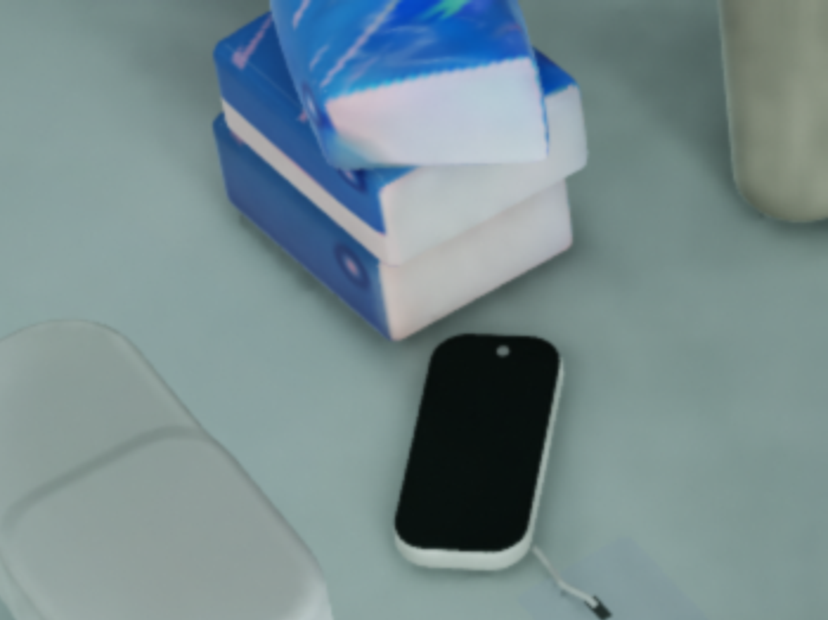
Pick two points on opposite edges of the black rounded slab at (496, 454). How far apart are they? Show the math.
Physical size: about 6.1 cm
Opposite edges: (411, 437), (546, 464)
Size in pixels = sqrt((546 - 411)^2 + (464 - 437)^2) = 138 px
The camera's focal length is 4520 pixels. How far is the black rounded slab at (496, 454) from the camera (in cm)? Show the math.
Distance from the camera = focal length * physical size / size in pixels = 4520 * 6.1 / 138 = 199.8 cm
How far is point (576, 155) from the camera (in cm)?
198.7
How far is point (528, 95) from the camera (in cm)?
190.7
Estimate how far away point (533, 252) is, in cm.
202.9
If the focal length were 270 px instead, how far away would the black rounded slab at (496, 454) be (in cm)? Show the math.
Distance from the camera = focal length * physical size / size in pixels = 270 * 6.1 / 138 = 11.9 cm
